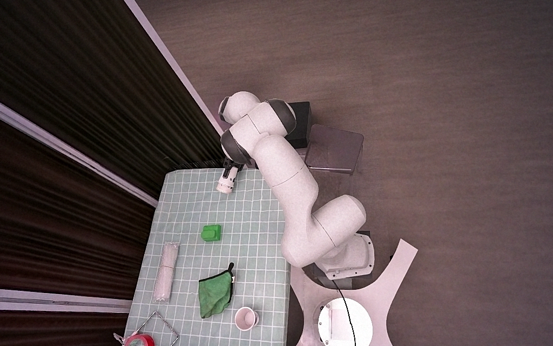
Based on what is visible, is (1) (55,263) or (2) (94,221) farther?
(2) (94,221)

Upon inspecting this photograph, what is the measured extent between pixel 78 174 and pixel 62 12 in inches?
25.41

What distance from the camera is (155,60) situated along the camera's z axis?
1.202 metres

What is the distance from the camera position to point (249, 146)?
30.80 inches

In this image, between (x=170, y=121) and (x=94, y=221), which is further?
(x=170, y=121)

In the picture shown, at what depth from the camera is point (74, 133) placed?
1227mm

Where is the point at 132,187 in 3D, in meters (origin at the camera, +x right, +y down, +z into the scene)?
(-0.765, 0.076, 1.607)

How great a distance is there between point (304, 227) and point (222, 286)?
21.19 inches

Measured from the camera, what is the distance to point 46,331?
1.055m

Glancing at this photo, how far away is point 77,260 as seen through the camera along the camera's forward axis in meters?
1.198

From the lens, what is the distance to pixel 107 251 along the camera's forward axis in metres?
1.363

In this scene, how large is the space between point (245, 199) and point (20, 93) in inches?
34.35

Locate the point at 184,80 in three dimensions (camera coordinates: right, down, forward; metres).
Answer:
(-0.404, -0.404, 1.332)

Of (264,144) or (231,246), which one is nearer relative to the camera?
(264,144)

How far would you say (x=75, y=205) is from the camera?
1.247 m

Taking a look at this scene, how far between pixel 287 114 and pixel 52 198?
0.977m

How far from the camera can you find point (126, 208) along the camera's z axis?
61.11 inches

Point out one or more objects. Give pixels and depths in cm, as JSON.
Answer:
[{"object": "stool", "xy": [339, 152], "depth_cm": 157.2}, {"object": "paper cup", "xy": [231, 179], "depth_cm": 129.4}, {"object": "green toy block", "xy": [215, 230], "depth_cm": 125.1}, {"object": "crumpled green towel", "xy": [218, 297], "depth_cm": 112.1}, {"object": "silver metal frame stand", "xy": [175, 333], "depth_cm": 114.2}]
